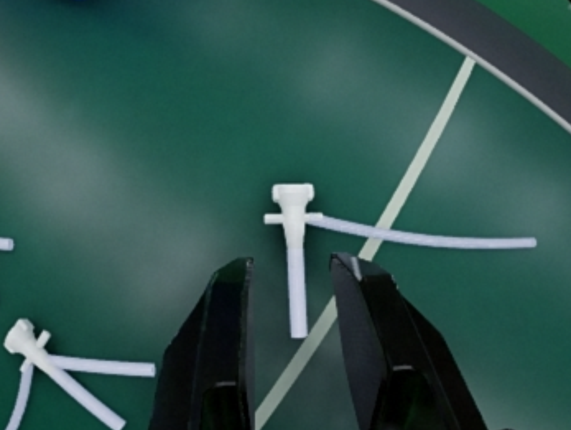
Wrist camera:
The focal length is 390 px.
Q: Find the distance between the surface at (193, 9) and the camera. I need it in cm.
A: approximately 15.3 cm
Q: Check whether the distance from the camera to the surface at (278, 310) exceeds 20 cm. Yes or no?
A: no
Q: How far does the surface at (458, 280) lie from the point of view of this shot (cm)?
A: approximately 12.9 cm
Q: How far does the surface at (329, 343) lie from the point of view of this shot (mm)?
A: approximately 122 mm
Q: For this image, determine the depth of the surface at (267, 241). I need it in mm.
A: approximately 130 mm
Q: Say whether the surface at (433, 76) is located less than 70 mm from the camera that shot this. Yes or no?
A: no
